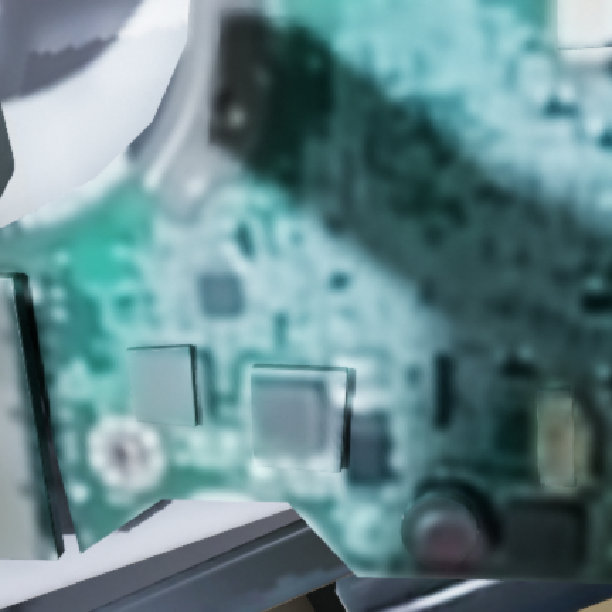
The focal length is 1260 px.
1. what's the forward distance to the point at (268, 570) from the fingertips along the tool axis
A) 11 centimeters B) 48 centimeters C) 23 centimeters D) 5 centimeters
D)
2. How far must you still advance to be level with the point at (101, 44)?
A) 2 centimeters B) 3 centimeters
B)
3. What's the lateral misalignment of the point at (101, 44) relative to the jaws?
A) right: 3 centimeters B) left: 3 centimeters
B)
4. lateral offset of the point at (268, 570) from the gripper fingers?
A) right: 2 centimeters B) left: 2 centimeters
B)
